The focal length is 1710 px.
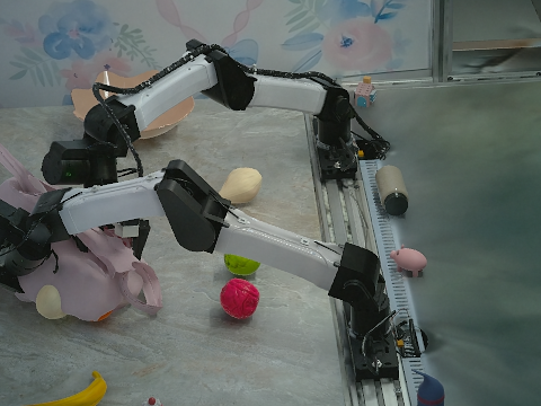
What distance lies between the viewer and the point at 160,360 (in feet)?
9.046

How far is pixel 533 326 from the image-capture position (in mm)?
2807

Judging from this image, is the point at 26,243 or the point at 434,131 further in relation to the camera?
the point at 434,131

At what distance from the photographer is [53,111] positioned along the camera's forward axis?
347.3 cm

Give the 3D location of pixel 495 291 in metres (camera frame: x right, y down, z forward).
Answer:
(0.380, 0.149, 2.895)

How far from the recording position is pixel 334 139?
3244 mm

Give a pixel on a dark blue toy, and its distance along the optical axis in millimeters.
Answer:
(428, 390), 2584 millimeters

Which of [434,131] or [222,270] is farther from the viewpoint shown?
[434,131]

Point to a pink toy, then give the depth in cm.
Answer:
[417,259], 292.0 cm

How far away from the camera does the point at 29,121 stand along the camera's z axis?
3.441 meters

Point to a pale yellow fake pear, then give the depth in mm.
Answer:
[244, 182], 3121 mm

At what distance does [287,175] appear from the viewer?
10.623ft

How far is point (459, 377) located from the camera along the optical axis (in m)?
2.698

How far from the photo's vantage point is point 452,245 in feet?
9.901

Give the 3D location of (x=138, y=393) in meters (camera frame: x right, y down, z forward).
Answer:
(-0.208, 0.298, 2.687)

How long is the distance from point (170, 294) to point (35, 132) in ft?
2.114

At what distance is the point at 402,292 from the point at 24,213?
0.649 meters

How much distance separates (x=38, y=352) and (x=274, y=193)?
0.613m

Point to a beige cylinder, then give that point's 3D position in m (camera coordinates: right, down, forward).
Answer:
(384, 182), at (0.208, -0.038, 3.115)

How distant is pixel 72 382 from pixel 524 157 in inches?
41.02

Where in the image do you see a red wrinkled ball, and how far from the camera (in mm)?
(245, 302), 2814 mm

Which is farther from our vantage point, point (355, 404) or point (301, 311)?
point (301, 311)

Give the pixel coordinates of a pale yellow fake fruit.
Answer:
(51,311)
